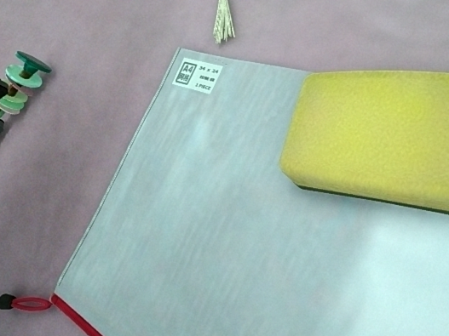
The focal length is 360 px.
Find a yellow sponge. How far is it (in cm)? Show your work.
Position in the image: (357, 134)
Edge pixels: (379, 201), (401, 70)
Size in the image = sqrt((401 - 379)^2 + (201 - 70)^2) = 133 px
Physical size: about 7.4 cm
Distance from the camera = focal length * physical size / size in the image = 360 * 7.4 / 133 = 20.0 cm
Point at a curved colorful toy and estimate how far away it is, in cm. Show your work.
Position in the image: (14, 104)
Edge pixels: (1, 117), (36, 57)
Size in the image = sqrt((36 - 1)^2 + (117 - 57)^2) = 69 px
Physical size: about 7.9 cm
Distance from the camera = focal length * physical size / size in the image = 360 * 7.9 / 69 = 41.2 cm
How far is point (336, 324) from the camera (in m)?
0.20
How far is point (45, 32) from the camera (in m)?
0.46
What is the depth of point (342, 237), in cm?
21.2
